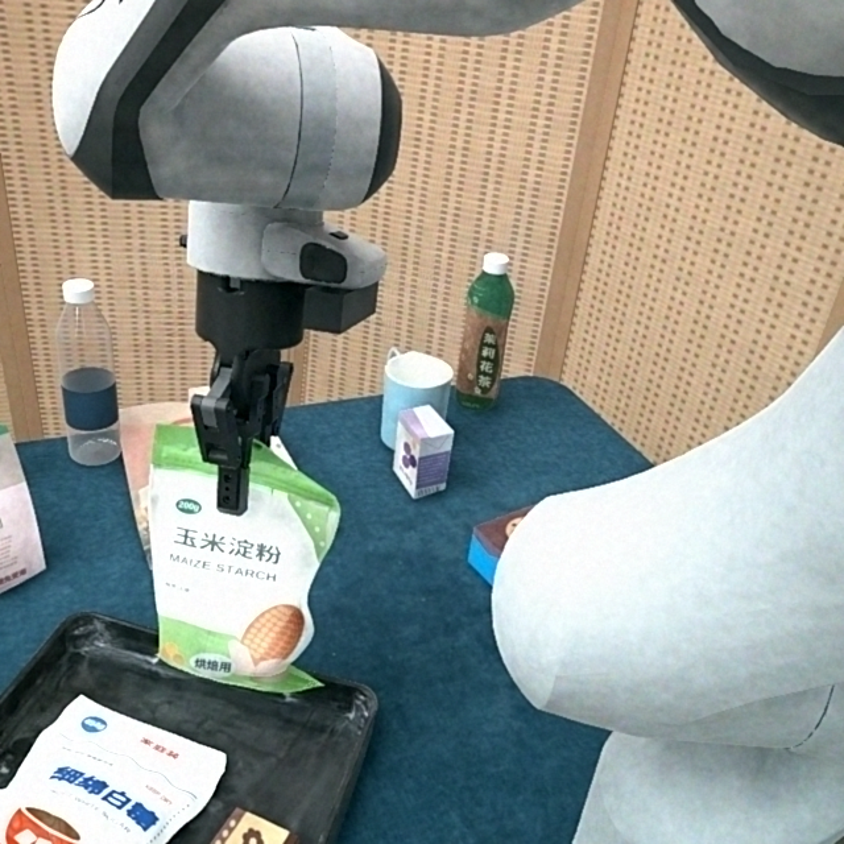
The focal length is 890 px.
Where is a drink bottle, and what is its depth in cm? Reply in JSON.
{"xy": [485, 346], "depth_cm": 116.3}
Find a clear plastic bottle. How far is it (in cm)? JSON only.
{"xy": [91, 418], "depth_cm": 98.7}
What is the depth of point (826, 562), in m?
0.27
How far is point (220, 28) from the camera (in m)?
0.34
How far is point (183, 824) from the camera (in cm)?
65.4
